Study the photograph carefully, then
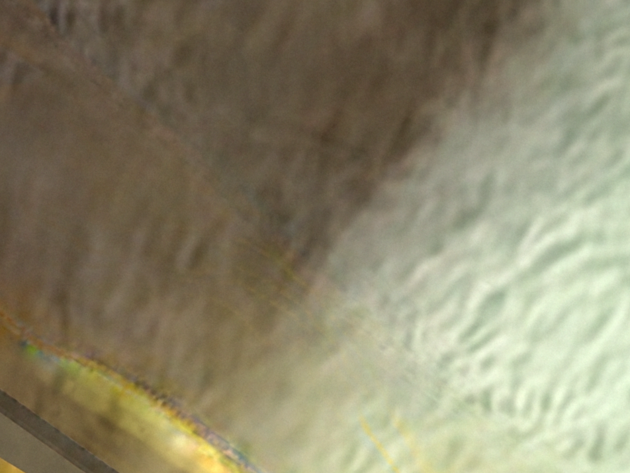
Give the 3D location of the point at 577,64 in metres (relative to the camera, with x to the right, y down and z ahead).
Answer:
(0.093, -0.061, 0.884)

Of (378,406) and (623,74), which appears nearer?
(378,406)

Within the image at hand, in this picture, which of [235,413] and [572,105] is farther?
[572,105]

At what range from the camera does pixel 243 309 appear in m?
0.84

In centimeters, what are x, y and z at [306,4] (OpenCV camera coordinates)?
(-0.3, -8.3, 89.5)

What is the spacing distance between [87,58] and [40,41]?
2.1cm

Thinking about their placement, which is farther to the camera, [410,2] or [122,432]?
[410,2]

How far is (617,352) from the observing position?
0.83m

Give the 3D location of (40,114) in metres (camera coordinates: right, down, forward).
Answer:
(-0.096, -0.043, 0.874)

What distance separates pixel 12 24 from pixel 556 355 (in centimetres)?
23.0

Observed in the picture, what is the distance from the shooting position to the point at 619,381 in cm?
82.8

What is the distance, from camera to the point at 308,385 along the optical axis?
2.718 feet

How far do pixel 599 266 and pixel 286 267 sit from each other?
0.353 feet

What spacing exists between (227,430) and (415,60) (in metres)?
0.16

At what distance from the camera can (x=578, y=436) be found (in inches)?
32.23

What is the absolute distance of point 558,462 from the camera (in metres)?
0.82

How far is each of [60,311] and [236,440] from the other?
77 mm

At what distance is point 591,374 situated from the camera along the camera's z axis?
2.710 feet

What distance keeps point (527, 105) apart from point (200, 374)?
0.504 ft

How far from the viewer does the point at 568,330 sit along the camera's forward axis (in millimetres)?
836

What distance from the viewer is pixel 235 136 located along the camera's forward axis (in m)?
0.87
